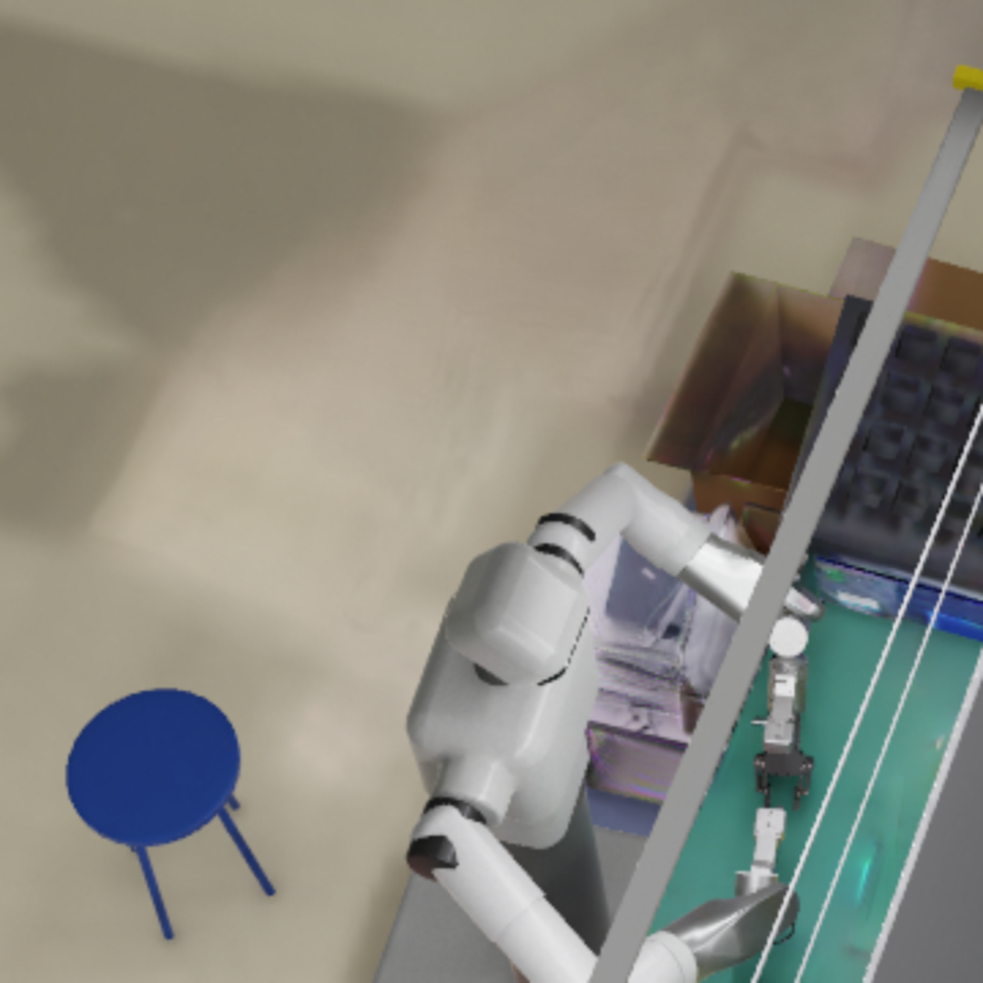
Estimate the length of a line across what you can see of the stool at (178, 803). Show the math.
Actual size ≈ 23.4 cm
Edge pixels: (101, 837), (239, 777)
Size in pixels = √((239 − 101)² + (837 − 777)²) = 150 px
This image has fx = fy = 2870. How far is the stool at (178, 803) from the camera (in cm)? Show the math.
Distance from the camera = focal length × actual size ÷ size in pixels = 2870 × 23.4 ÷ 150 = 447.7 cm
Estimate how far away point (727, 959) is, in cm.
380.0
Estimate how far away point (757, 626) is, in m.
3.426
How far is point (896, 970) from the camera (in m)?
3.663
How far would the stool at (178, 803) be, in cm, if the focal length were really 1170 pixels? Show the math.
Distance from the camera = focal length × actual size ÷ size in pixels = 1170 × 23.4 ÷ 150 = 182.5 cm
